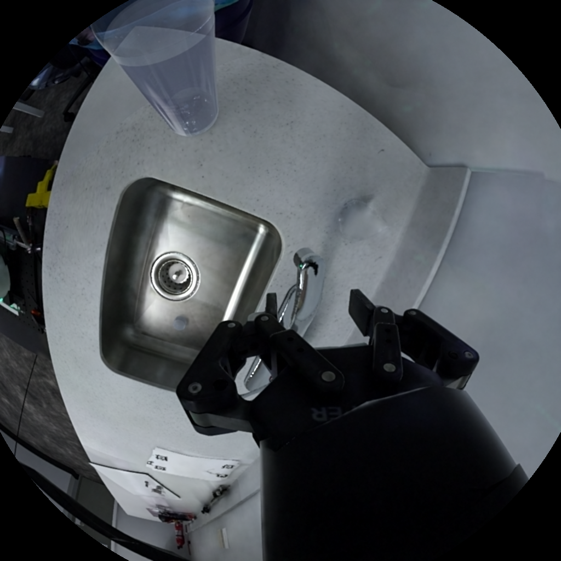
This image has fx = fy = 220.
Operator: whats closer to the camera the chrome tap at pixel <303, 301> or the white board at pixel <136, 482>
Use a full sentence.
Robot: Comparing the chrome tap at pixel <303, 301> with the white board at pixel <136, 482>, the nearer to the camera is the chrome tap.
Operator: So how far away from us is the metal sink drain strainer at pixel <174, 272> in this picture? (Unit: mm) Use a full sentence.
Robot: In this image, the depth of the metal sink drain strainer at pixel <174, 272> is roughly 475 mm.
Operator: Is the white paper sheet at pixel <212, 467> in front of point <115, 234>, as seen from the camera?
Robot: No.
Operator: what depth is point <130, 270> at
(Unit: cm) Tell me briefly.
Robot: The distance from the camera to point <130, 270> is 40.0 cm.
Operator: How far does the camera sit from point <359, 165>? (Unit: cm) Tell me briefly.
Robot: The distance between the lens and point <359, 165> is 30.7 cm.
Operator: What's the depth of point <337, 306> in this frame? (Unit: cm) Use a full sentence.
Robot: In this image, the depth of point <337, 306> is roughly 39.0 cm.
